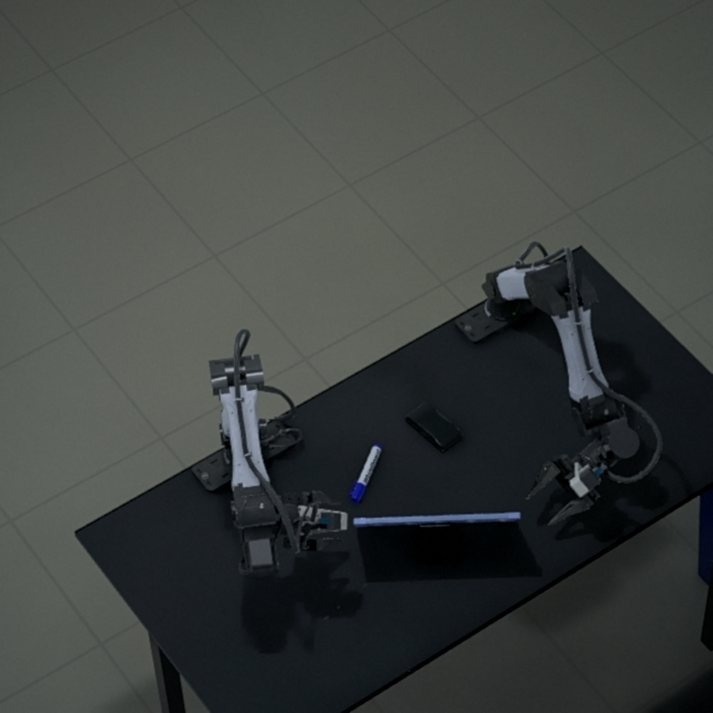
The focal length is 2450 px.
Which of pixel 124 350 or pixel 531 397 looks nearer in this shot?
pixel 531 397

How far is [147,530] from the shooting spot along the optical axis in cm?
459.7

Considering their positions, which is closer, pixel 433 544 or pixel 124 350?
pixel 433 544

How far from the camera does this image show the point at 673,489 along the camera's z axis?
4.62m

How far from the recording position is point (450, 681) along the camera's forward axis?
17.172 ft

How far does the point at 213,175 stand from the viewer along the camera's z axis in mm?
6181

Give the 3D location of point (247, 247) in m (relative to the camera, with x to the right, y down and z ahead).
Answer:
(-0.267, -0.267, 6.025)

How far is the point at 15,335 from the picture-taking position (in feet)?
19.26

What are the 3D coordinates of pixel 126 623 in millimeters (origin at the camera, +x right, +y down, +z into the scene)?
(-502, 582, 5350)

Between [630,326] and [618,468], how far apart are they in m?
0.35

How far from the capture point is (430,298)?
232.54 inches

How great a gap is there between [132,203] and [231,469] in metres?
1.62

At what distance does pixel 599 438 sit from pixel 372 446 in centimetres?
44.9

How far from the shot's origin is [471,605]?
14.681ft

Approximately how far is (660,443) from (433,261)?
1600 millimetres

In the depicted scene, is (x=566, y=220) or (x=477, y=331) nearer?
(x=477, y=331)

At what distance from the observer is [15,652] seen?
17.429 ft
